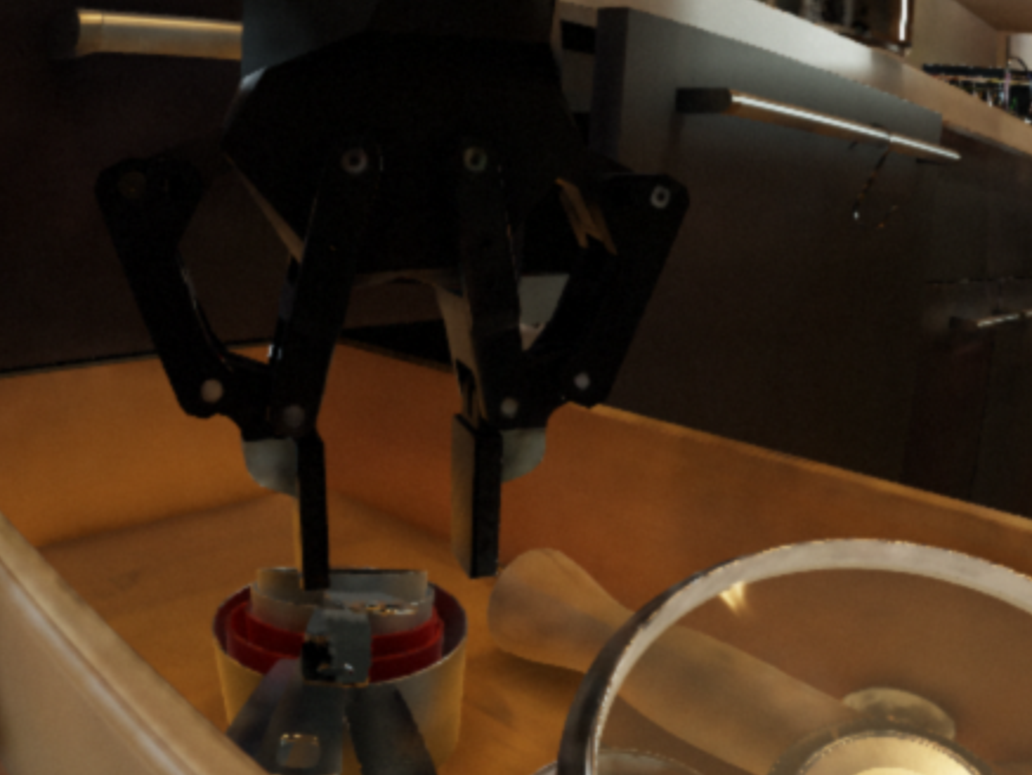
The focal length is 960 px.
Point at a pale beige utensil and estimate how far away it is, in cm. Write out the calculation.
Pixel: (551, 624)
Endpoints: (517, 654), (585, 572)
Apparent size = sqrt((585 - 517)^2 + (654 - 572)^2) = 107 px
Physical size: about 4.1 cm
Depth = focal length * physical size / apparent size = 960 * 4.1 / 107 = 36.8 cm
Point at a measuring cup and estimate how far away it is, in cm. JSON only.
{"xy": [393, 587], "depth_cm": 29.0}
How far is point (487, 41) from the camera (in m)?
0.20
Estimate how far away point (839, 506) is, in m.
0.34
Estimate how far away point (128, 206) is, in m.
0.18
